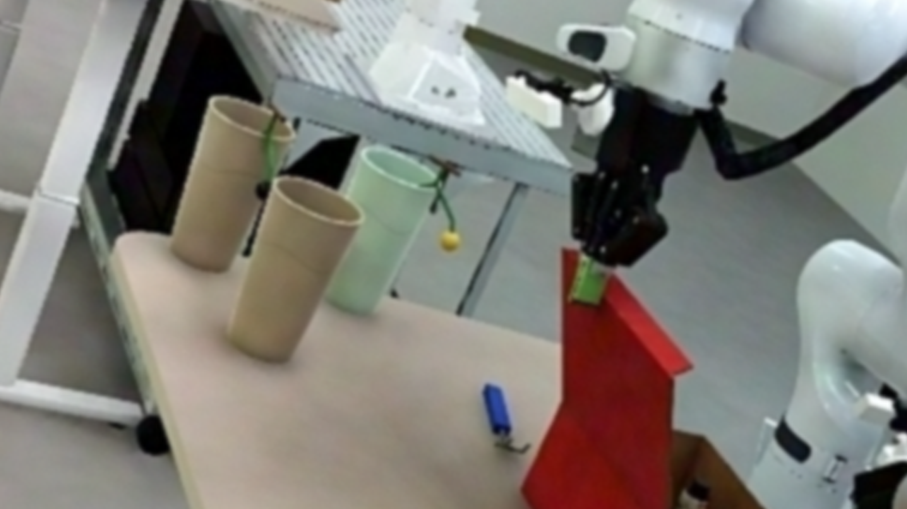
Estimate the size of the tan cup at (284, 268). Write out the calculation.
Real span: about 17.3 cm
Opposite edges: (243, 352), (325, 187)
Span in pixels = sqrt((325 - 243)^2 + (352 - 187)^2) = 184 px
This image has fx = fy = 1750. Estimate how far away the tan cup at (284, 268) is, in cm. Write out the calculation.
Distance from the camera = focal length * real span / span in pixels = 1750 * 17.3 / 184 = 164.5 cm
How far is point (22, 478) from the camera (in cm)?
301.7
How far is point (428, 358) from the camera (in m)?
1.816
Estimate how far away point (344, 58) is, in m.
3.239
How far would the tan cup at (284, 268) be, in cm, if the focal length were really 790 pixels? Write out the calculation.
Distance from the camera = focal length * real span / span in pixels = 790 * 17.3 / 184 = 74.3 cm
